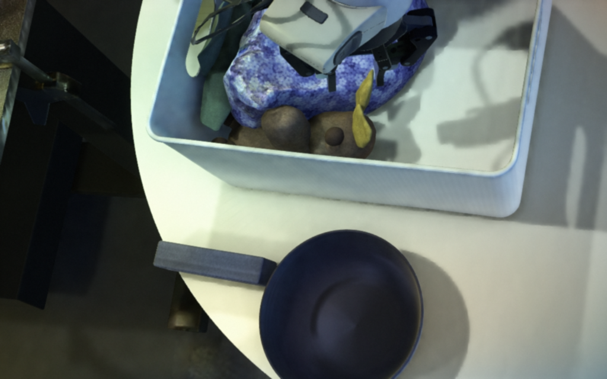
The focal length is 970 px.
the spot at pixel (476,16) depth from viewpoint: 1087 mm.
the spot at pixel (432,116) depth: 1066 mm.
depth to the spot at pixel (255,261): 1037 mm.
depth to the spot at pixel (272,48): 1035 mm.
